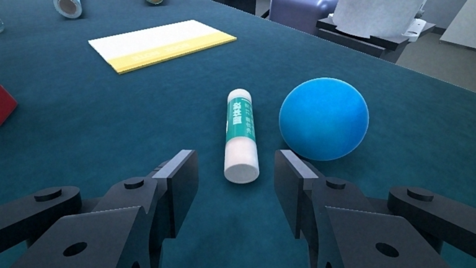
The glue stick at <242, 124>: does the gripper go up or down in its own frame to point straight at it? up
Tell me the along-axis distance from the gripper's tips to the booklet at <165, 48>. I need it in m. ~0.253 meters
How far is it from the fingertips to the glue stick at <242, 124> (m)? ~0.069 meters
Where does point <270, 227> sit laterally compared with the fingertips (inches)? right: 0.9 inches
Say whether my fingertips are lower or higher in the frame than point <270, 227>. higher
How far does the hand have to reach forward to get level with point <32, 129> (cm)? ~9.2 centimeters
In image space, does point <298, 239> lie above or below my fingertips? below
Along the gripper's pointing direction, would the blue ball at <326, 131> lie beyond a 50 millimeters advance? no
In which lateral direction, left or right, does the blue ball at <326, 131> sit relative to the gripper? right
